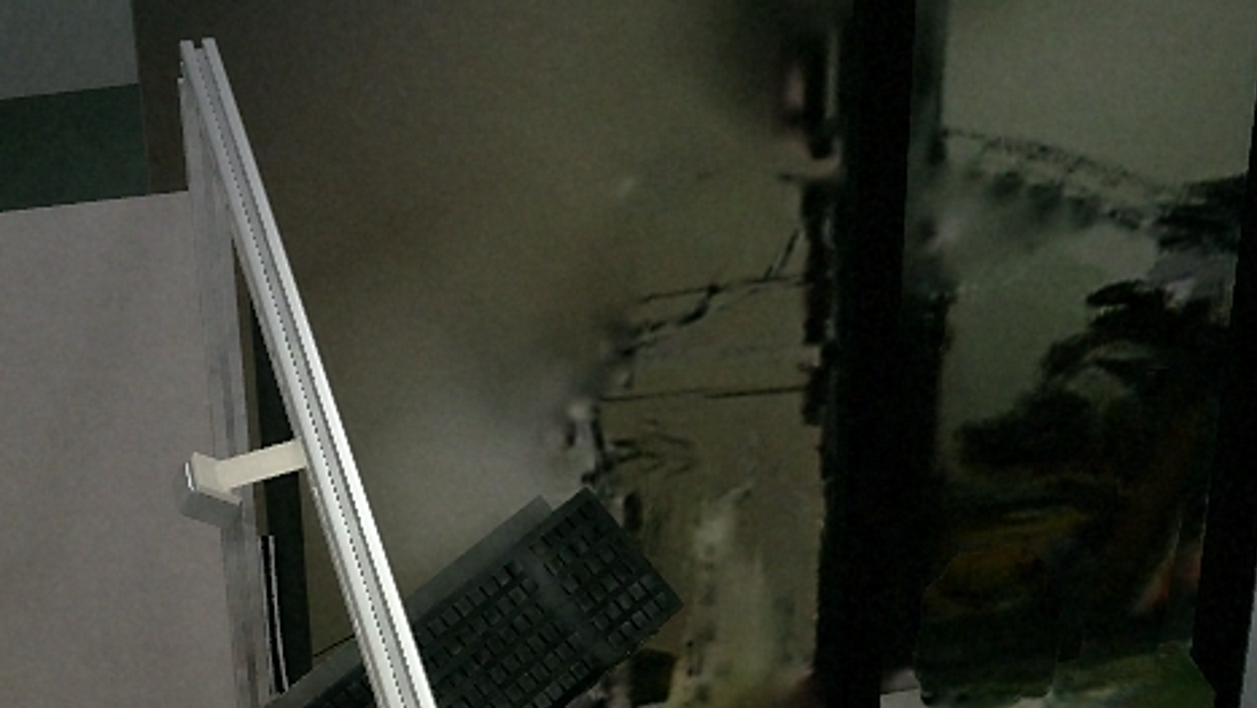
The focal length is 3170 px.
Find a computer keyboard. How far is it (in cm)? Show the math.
Position in the image: (553, 612)
Edge pixels: (473, 573), (575, 697)
Size in the image = √((575 - 473)² + (697 - 573)²) = 161 px
Real size ≈ 15.7 cm
Depth = focal length · real size / size in the image = 3170 · 15.7 / 161 = 309.1 cm
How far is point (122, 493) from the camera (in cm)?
290.2
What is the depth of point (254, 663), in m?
3.035
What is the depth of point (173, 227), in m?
2.772
